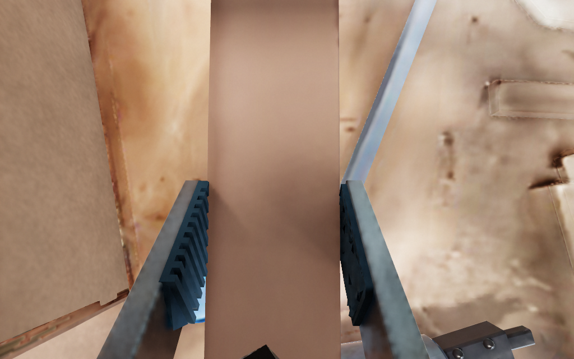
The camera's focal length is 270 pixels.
How far ahead of your fingertips is the long metal ruler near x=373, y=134, counting only the way the gripper faces? Tell me briefly. 229 millimeters ahead.
If I wanted my jaws lined up with the long metal ruler, how far would I slide sideways? Tell me briefly. Approximately 114 millimeters right.
